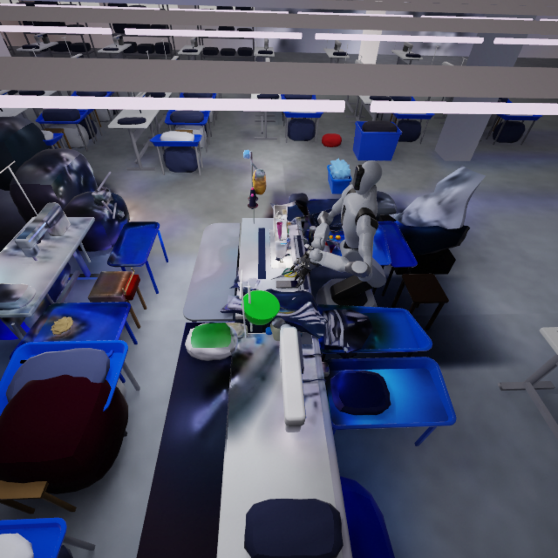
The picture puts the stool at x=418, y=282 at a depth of 9.1 feet.
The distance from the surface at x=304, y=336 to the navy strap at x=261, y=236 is 3.5 feet.
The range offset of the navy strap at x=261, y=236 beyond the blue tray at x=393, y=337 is 1.4 feet.
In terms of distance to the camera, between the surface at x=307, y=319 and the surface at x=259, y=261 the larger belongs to the surface at x=259, y=261.
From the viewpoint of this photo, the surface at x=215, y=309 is 7.2 feet away.
